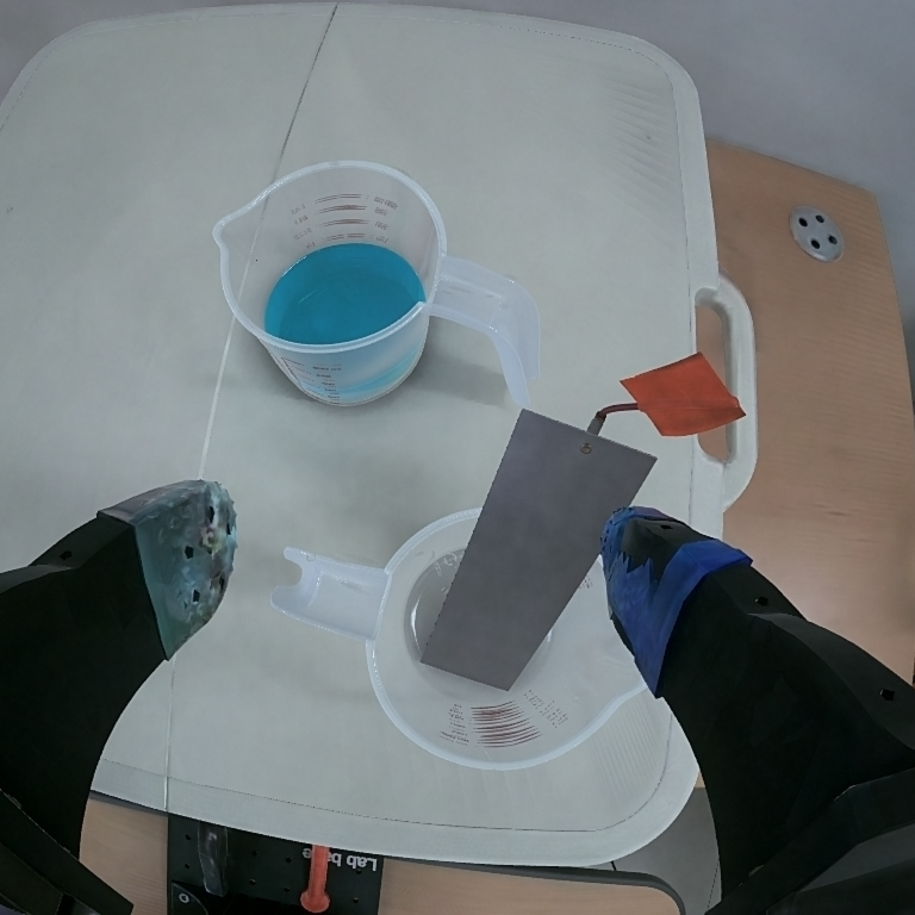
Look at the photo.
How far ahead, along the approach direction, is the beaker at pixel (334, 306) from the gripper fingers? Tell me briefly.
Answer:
Roughly 17.6 cm.
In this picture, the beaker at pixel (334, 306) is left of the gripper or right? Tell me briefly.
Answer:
Should be left.
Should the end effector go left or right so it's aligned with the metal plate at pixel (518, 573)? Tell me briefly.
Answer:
Right for the metal plate at pixel (518, 573).
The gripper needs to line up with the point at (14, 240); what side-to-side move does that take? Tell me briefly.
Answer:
29.3 cm left.
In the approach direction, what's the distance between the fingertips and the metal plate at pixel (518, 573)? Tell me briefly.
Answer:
I'd say 6.7 cm.
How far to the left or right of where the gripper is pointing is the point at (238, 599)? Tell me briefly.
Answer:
It comes to 10.2 cm left.
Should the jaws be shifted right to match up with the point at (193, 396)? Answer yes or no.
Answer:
No
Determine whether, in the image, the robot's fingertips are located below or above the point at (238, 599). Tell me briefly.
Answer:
The robot's fingertips appear above the point at (238, 599) in the image.
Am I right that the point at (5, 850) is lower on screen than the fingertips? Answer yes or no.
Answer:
Yes.
